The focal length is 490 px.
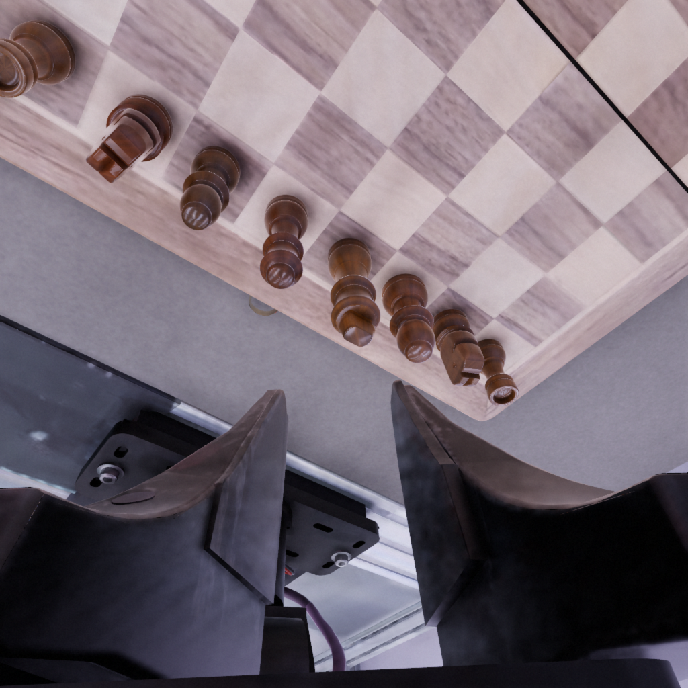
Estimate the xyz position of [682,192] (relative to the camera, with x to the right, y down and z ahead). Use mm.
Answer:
(135, -60, 195)

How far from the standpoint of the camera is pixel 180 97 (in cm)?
16.5

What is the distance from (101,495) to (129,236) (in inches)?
6.71

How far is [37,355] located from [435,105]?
9.21 inches

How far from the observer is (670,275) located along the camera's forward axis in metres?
0.220

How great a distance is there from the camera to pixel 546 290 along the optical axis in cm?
22.3

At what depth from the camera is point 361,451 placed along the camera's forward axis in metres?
0.331

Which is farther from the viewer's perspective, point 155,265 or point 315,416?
point 315,416

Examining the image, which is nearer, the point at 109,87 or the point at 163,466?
the point at 109,87

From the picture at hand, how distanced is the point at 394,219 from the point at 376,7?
71mm

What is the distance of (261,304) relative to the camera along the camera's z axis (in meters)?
0.252

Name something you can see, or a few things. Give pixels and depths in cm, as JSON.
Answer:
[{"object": "dark chess rook", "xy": [24, 49], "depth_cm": 13.4}, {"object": "dark chess bishop", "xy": [205, 169], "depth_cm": 16.8}, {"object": "dark chess knight", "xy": [465, 367], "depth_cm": 20.1}, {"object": "dark chess king", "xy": [350, 254], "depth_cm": 19.3}]

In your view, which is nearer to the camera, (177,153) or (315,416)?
(177,153)

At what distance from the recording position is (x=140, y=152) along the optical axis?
0.142 m

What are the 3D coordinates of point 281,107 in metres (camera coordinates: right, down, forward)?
(-0.021, -0.082, 0.169)

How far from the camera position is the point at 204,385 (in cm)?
28.6

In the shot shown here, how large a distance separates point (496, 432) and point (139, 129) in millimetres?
273

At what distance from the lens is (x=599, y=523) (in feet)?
0.131
